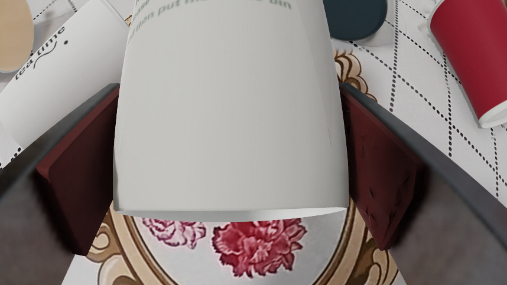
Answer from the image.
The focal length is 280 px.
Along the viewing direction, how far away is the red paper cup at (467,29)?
~16.6 cm

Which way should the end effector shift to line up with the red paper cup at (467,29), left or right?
Right

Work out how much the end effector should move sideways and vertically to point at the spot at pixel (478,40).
Right by 19.1 cm; up by 2.2 cm

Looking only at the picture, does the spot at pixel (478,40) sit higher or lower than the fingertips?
Higher

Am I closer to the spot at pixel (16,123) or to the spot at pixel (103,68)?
The spot at pixel (103,68)

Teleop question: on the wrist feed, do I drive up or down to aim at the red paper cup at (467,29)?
Up

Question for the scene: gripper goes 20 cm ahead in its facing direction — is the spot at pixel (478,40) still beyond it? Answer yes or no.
No

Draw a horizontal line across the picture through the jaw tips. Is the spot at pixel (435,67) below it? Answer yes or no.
No

